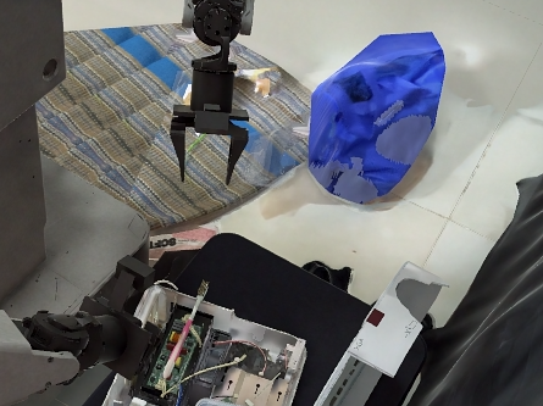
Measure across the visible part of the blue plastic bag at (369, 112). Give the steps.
Real size ~ 28.2 cm
Edges: (311, 101), (434, 125)
Size in pixels = sqrt((434 - 311)**2 + (125 - 101)**2) = 125 px
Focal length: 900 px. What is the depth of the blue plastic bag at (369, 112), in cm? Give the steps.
Distance from the camera = focal length * real size / size in pixels = 900 * 28.2 / 125 = 203.0 cm
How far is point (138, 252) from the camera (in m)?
1.542
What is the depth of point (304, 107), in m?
2.128
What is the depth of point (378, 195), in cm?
194.4
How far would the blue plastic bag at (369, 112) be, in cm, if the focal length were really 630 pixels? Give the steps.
Distance from the camera = focal length * real size / size in pixels = 630 * 28.2 / 125 = 142.1 cm
